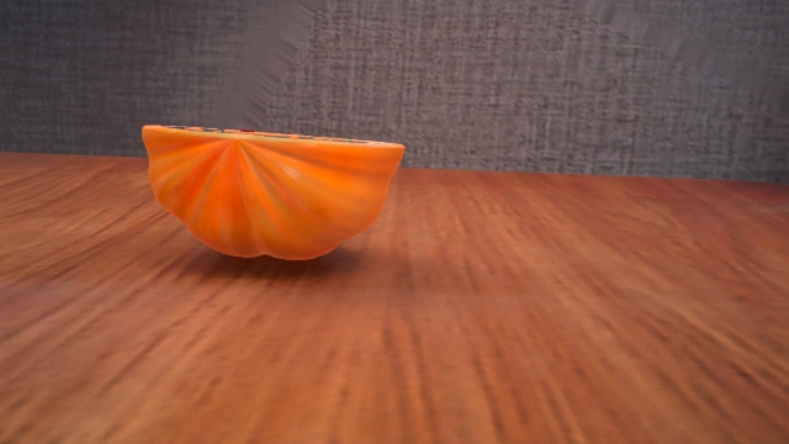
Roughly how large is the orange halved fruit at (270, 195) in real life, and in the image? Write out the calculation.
Real size ≈ 5.3 cm
Edges: (151, 185), (383, 206)
Size in pixels = sqrt((383 - 151)^2 + (206 - 185)^2) = 233 px
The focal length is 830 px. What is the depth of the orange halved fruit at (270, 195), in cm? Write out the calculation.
Depth = focal length * real size / size in pixels = 830 * 5.3 / 233 = 18.9 cm
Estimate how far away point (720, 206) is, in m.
0.31
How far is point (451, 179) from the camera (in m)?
0.35
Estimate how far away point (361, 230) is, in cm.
19.5
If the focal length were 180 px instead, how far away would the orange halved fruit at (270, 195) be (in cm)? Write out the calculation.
Depth = focal length * real size / size in pixels = 180 * 5.3 / 233 = 4.1 cm
